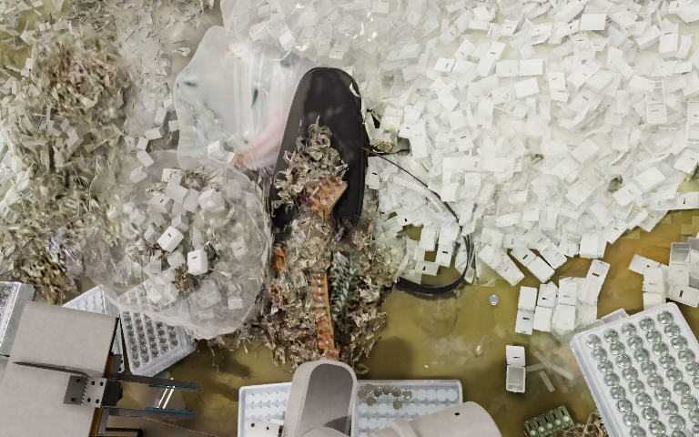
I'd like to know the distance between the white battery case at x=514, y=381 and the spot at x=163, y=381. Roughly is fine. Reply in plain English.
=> The real-world distance between the white battery case at x=514, y=381 and the spot at x=163, y=381 is approximately 15 in.
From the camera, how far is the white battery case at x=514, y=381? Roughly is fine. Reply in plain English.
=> Seen from the camera, the white battery case at x=514, y=381 lies at a depth of 23 in.
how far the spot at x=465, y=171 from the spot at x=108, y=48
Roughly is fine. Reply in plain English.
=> From the spot at x=465, y=171 to the spot at x=108, y=48 it is 26 in.
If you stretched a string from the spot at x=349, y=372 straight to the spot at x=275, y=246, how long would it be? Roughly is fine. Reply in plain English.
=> A string stretched from the spot at x=349, y=372 to the spot at x=275, y=246 would measure 9 in.
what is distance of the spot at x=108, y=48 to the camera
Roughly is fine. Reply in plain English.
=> In camera coordinates, the spot at x=108, y=48 has a depth of 37 in.
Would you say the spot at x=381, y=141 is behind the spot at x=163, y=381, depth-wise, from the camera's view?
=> yes
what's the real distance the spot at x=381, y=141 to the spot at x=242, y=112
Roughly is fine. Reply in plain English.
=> The Euclidean distance from the spot at x=381, y=141 to the spot at x=242, y=112 measures 8 in.
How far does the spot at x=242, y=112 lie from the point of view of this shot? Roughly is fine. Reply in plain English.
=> The picture puts the spot at x=242, y=112 at a depth of 28 in.
